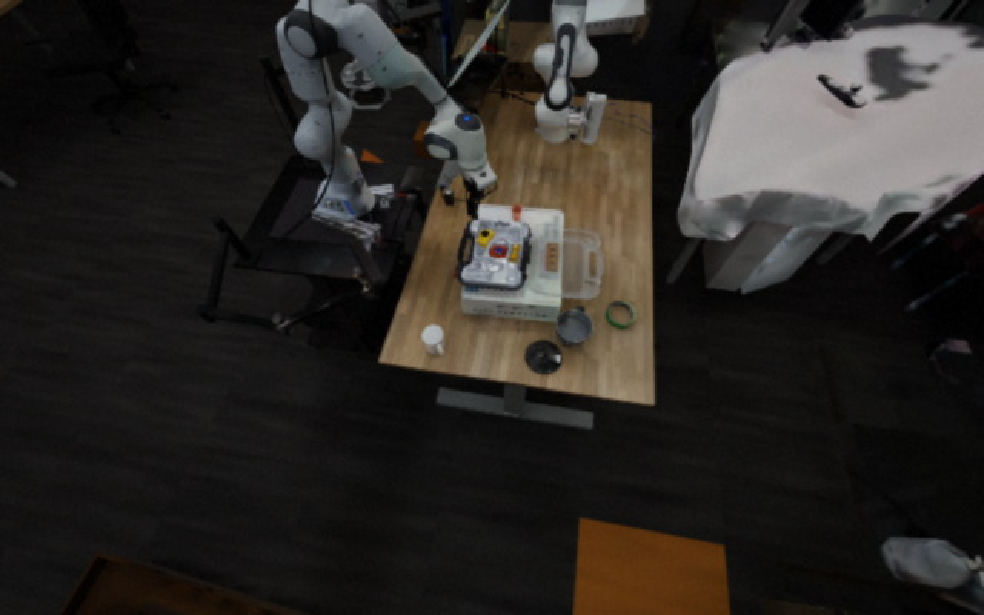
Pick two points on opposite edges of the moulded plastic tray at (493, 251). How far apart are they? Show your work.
Actual span ≈ 17.4 cm
Edge pixels: (473, 249), (522, 256)
Span in the image = √((522 - 473)² + (256 - 249)²) = 49 px
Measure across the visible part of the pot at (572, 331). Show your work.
Actual span ≈ 13.6 cm
Edge pixels: (559, 341), (587, 314)
Span in the image = √((587 - 559)² + (341 - 314)²) = 39 px
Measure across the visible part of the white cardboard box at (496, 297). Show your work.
Actual span ≈ 33.3 cm
Edge pixels: (461, 294), (561, 303)
Span in the image = √((561 - 461)² + (303 - 294)²) = 100 px
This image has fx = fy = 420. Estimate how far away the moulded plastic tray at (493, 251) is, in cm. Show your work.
Depth = focal length · actual span / span in the image = 420 · 17.4 / 49 = 149.1 cm
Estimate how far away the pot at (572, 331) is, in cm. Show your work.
Depth = focal length · actual span / span in the image = 420 · 13.6 / 39 = 146.5 cm
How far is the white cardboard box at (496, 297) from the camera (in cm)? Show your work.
Depth = focal length · actual span / span in the image = 420 · 33.3 / 100 = 139.9 cm
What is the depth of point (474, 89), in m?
1.847
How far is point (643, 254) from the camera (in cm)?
162.3
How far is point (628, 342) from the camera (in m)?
1.439
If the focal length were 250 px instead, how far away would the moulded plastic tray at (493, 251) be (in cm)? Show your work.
Depth = focal length · actual span / span in the image = 250 · 17.4 / 49 = 88.8 cm
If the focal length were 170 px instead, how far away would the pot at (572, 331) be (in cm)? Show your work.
Depth = focal length · actual span / span in the image = 170 · 13.6 / 39 = 59.3 cm
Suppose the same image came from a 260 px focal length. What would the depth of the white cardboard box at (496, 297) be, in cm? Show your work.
Depth = focal length · actual span / span in the image = 260 · 33.3 / 100 = 86.6 cm
